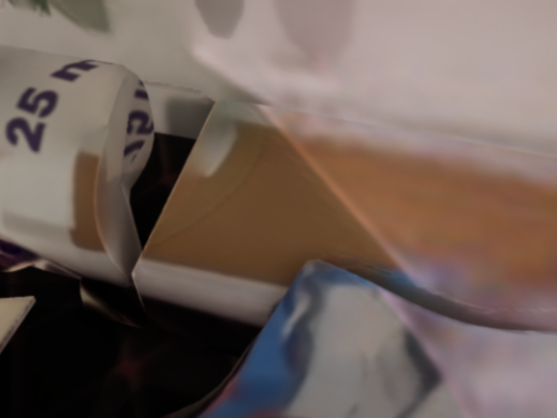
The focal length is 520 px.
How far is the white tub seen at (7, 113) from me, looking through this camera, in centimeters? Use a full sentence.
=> In camera coordinates, the white tub seen at (7, 113) has a depth of 20.1 cm.
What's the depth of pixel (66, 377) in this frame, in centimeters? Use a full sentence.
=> The camera depth at pixel (66, 377) is 22.0 cm.
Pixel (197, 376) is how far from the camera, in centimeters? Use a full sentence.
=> From the lens, pixel (197, 376) is about 22.5 cm away.
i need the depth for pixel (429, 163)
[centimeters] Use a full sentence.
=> The depth of pixel (429, 163) is 26.0 cm.
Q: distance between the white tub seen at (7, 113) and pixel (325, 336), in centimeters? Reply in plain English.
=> Straight-line distance, the white tub seen at (7, 113) to pixel (325, 336): 15.0 cm.
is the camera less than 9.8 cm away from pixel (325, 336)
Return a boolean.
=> false
